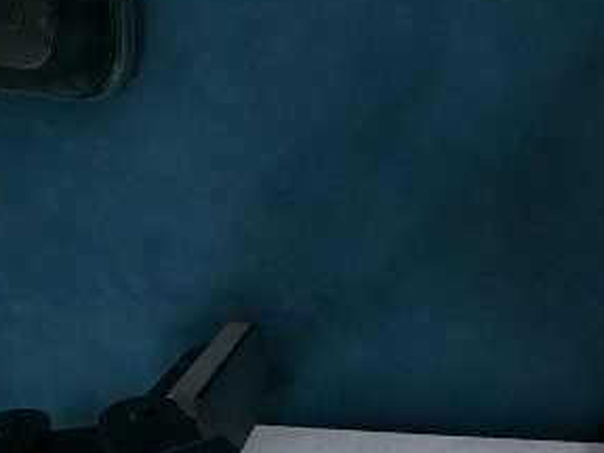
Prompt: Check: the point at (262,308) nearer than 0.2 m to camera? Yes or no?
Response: Yes.

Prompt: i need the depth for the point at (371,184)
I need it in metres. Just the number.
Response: 0.140

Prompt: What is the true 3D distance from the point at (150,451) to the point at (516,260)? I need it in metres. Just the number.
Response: 0.082

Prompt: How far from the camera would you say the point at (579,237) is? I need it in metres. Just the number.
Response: 0.133

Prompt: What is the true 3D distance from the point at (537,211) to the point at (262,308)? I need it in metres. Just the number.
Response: 0.065

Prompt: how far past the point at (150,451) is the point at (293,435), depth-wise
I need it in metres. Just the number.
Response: 0.056

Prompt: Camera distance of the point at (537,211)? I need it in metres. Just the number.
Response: 0.134

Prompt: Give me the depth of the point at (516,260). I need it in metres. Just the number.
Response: 0.137

